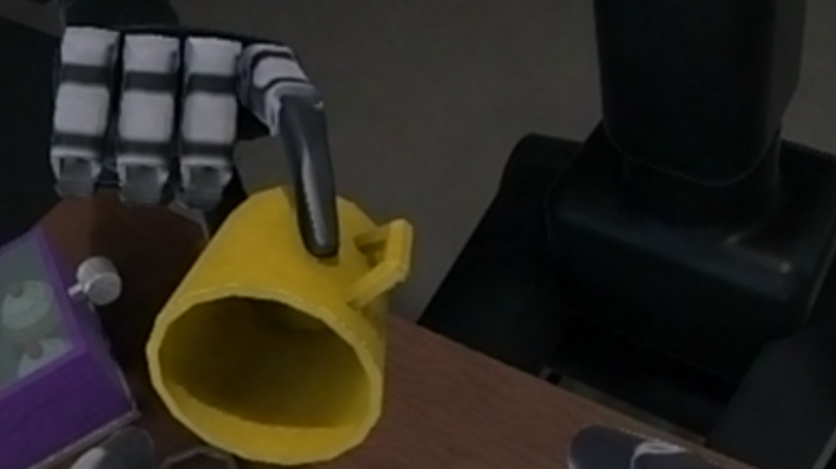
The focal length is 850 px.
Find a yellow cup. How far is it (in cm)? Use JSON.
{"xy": [276, 335], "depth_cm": 26.4}
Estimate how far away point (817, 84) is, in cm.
164.1
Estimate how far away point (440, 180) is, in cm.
168.5
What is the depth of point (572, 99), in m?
1.780
